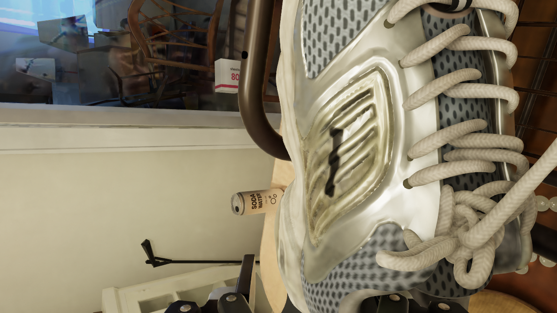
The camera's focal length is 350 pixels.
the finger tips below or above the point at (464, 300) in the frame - above
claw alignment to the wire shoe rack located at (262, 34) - 2.4 cm to the left, 13.0 cm up
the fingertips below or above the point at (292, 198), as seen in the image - below
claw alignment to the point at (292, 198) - 0.7 cm to the left, 3.9 cm up
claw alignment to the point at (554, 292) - 32.4 cm to the right, 15.3 cm down
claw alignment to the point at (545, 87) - 31.4 cm to the right, 9.3 cm up
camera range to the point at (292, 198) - 19.6 cm
